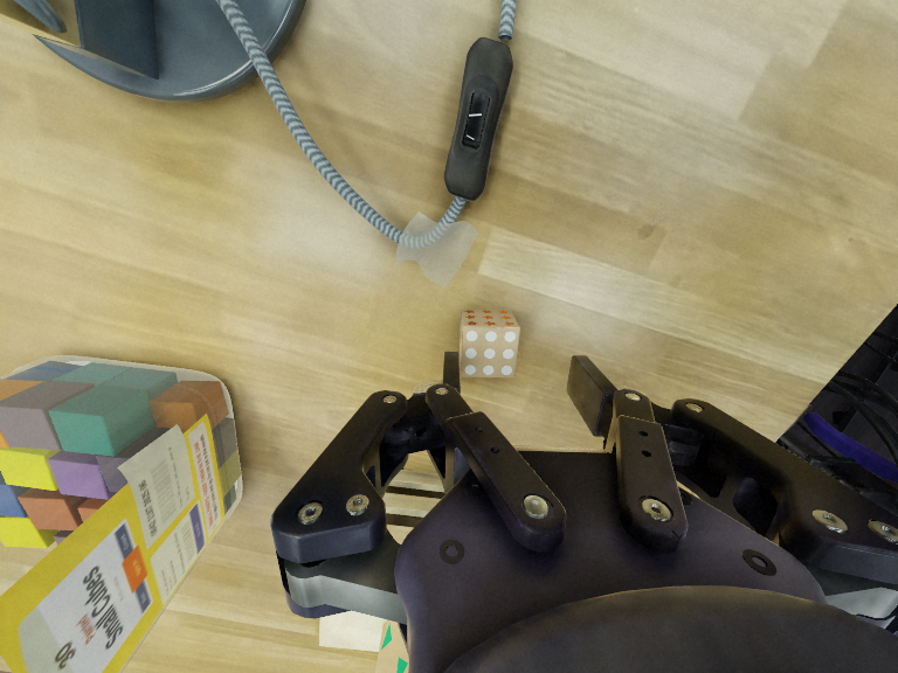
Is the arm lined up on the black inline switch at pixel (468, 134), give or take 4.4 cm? No
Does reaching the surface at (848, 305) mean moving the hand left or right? Right
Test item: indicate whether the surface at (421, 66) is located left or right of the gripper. Left
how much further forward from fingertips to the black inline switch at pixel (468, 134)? 1.1 cm
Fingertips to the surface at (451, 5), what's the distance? 16.5 cm
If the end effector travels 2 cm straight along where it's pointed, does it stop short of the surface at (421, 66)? Yes
